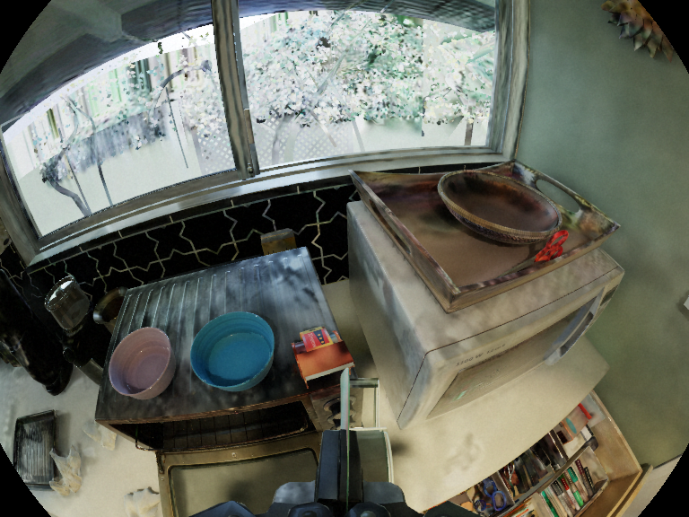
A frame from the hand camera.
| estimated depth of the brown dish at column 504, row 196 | 51 cm |
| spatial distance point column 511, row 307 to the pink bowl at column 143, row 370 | 54 cm |
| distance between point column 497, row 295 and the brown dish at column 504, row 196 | 28 cm |
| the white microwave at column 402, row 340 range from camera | 36 cm |
